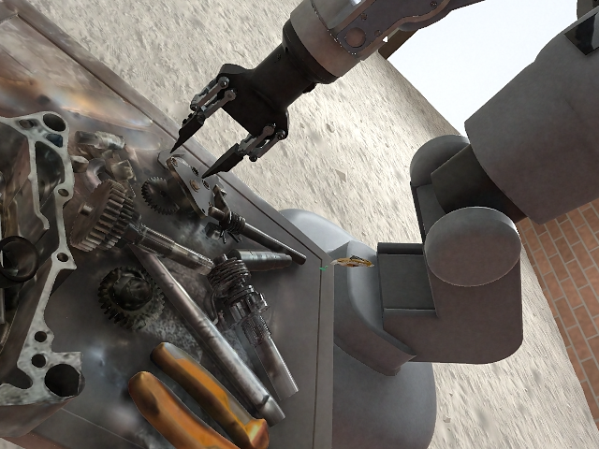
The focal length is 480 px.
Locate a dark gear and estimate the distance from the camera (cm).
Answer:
[123, 300], 39.2 cm

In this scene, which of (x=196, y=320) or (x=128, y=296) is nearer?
(x=128, y=296)

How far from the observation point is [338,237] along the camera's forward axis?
114.5 centimetres

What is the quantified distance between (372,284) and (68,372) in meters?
0.744

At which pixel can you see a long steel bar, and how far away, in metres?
[228,354], 0.428 metres

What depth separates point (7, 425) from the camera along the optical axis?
0.888ft

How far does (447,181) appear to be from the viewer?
77.9 centimetres

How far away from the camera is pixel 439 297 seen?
2.737 ft

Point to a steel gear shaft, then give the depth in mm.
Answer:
(109, 223), 372 mm

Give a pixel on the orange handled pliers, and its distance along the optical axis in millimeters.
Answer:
[147,398], 350 millimeters

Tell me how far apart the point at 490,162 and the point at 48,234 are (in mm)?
586

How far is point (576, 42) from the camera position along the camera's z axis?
0.636m

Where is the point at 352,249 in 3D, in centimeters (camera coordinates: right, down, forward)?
(11.1, 5.2, 99.5)

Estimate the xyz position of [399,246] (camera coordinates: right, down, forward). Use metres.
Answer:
(0.214, 0.047, 1.018)

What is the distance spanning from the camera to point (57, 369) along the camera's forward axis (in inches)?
11.08

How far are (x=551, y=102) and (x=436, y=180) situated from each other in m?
0.219

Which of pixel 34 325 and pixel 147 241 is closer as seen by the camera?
pixel 34 325

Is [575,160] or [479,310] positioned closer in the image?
[575,160]

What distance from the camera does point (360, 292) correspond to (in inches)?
36.34

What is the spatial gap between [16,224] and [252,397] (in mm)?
239

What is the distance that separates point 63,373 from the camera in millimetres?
284
